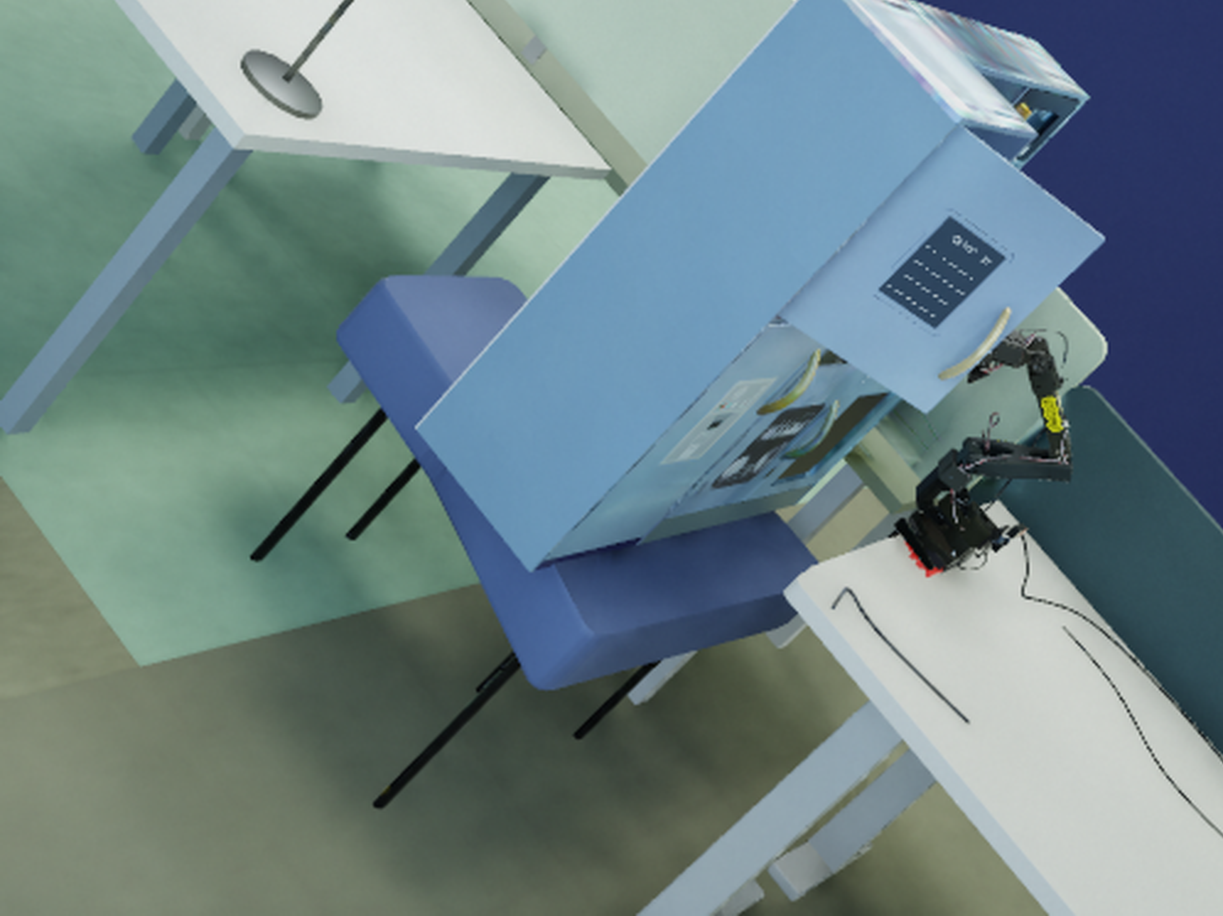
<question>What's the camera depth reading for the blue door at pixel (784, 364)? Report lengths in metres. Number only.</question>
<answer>2.6</answer>
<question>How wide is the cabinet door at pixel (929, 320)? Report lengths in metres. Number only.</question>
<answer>0.3</answer>
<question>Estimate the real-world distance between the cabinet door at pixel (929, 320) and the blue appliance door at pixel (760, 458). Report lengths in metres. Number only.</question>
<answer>0.5</answer>
